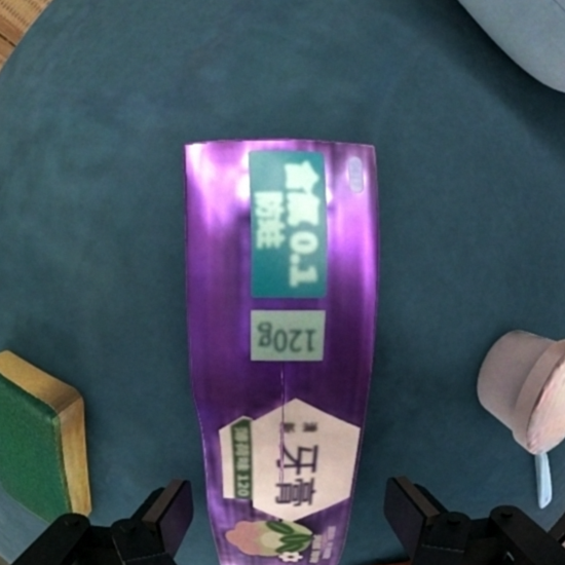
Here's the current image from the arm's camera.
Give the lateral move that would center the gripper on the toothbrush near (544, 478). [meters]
right by 0.214 m

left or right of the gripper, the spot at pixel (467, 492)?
right

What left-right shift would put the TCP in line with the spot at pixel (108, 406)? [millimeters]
left by 92 mm

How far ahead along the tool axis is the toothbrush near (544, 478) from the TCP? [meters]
0.033 m

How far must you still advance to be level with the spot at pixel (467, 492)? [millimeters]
37 mm

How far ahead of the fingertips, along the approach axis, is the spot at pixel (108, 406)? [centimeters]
1.2 cm

